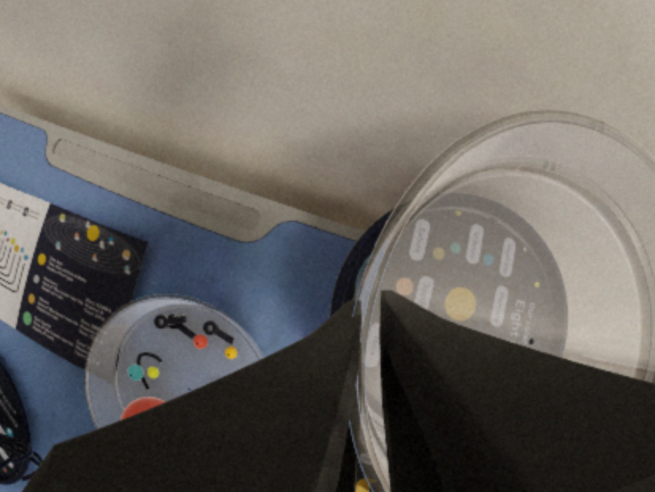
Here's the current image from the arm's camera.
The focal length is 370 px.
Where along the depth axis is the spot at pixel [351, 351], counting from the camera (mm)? 48 mm
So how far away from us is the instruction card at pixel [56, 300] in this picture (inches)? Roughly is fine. 9 in
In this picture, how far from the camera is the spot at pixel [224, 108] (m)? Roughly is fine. 0.19 m
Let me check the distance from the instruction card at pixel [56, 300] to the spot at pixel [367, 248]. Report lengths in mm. 236 mm
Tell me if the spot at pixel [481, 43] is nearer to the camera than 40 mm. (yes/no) no
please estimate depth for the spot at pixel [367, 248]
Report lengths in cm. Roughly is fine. 17 cm
